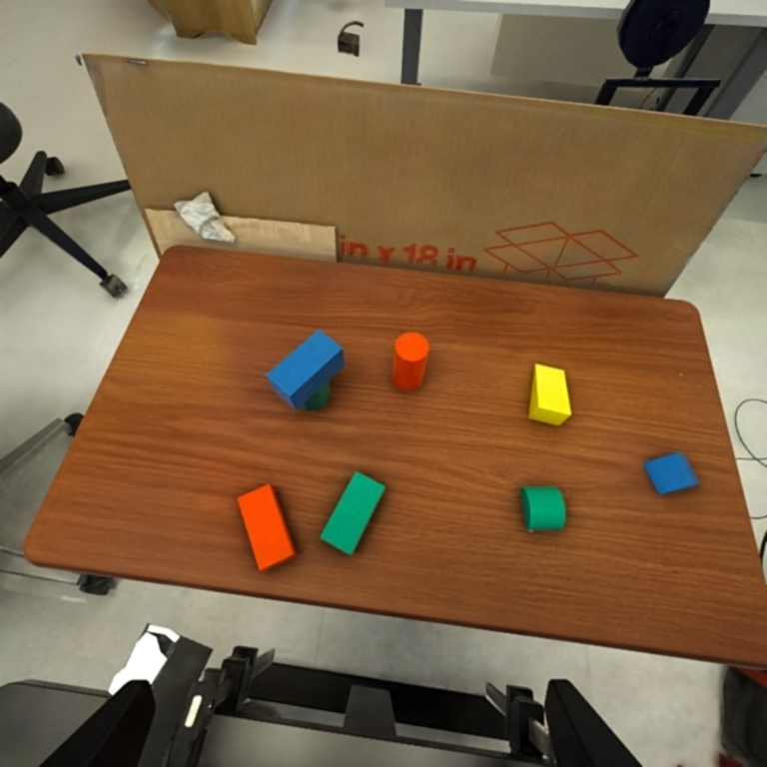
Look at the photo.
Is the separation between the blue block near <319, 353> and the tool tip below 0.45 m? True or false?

true

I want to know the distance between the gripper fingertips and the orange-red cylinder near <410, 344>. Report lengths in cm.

28.9

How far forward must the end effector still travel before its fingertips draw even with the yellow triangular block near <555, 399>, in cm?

29.1

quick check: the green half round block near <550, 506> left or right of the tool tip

right

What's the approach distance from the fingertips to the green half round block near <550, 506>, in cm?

22.6

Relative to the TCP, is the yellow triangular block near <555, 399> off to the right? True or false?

true

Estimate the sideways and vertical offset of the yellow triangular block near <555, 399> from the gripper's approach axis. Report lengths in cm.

right: 16.4, down: 4.6

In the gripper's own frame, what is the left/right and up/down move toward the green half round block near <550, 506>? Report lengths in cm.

right: 14.4, down: 11.5

